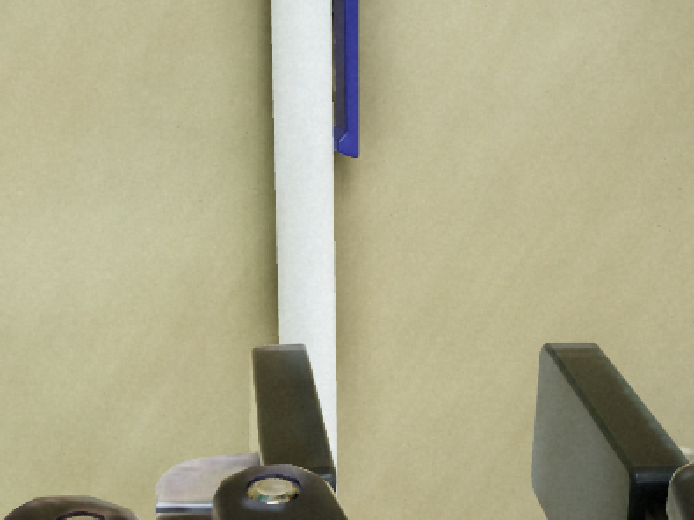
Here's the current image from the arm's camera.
- Say how far the tool tip is from the white pen seen at (313, 32). Answer in mm. Just the number.
= 74
- How close are the fingertips to the spot at pixel (431, 299), distance-wise? Answer in mm. Just the number.
= 75
